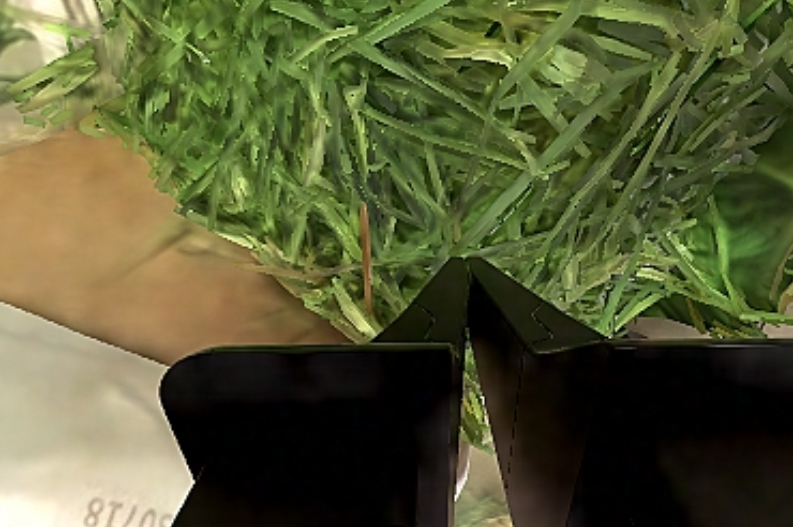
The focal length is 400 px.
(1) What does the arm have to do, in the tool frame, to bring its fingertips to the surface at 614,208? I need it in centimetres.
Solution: In the gripper's frame, the offset from the fingertips to the surface at 614,208 is 9.2 cm to the right, 2.0 cm down and 10.6 cm forward.
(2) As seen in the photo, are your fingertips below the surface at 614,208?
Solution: Yes.
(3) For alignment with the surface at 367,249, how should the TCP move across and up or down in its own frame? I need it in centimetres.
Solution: In the gripper frame, pointing the fingers straight at the surface at 367,249 calls for a shift of 4.5 cm to the left and 4.2 cm down.
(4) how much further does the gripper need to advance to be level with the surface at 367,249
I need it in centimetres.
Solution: The approach-axis offset between the TCP and the surface at 367,249 is 10.4 cm.
